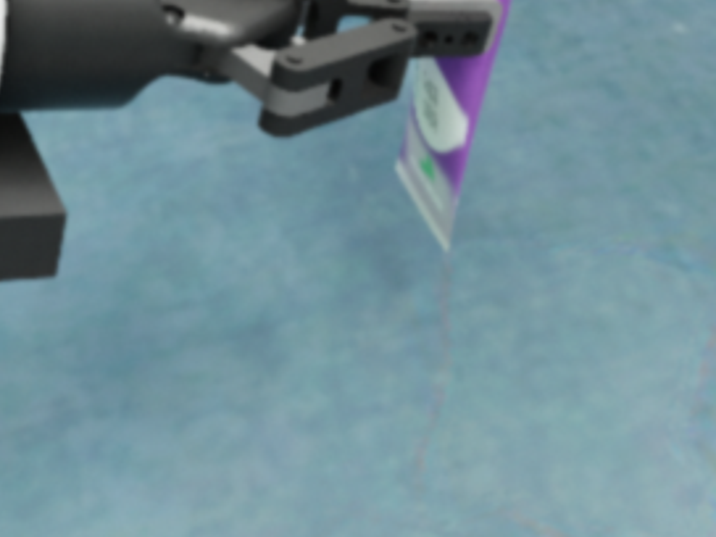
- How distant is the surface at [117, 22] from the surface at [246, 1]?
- around 46 millimeters
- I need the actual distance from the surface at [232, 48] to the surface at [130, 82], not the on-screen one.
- around 32 millimeters
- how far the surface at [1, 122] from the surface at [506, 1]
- around 174 millimeters
